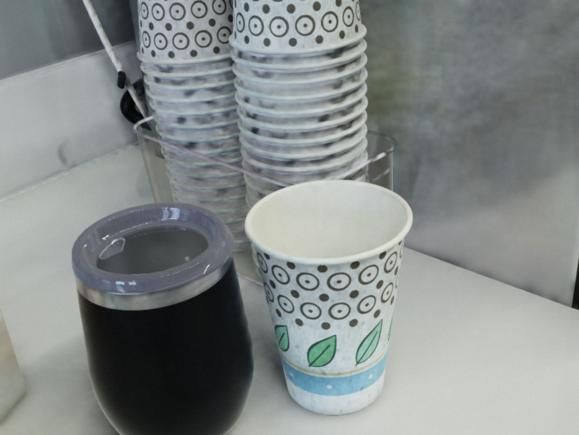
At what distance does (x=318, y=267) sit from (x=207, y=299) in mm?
55

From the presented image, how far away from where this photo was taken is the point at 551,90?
1.394ft

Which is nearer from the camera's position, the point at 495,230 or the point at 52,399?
the point at 52,399

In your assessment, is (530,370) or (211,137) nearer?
(530,370)

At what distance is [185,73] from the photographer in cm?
49.4

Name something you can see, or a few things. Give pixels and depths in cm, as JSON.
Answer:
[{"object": "single paper cup", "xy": [333, 364], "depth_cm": 38.0}, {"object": "container", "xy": [172, 247], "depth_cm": 35.7}, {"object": "nested paper cups", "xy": [186, 115], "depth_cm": 51.2}]

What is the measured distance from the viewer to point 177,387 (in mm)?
342

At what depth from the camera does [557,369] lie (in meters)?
0.42

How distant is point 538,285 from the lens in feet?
1.60

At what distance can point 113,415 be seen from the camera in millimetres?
360

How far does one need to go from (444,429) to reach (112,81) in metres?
0.53

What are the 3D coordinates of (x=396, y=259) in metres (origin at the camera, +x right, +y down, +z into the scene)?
(0.055, 0.022, 0.362)

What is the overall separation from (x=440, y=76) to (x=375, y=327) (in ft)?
0.63

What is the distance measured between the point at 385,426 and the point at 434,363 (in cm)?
6.2

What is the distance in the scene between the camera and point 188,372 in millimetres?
341

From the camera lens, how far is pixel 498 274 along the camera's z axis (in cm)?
50.7

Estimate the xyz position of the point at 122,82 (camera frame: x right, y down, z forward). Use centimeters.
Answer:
(-17.0, -13.7, 71.6)

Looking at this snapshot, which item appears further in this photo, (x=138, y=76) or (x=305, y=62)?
(x=138, y=76)
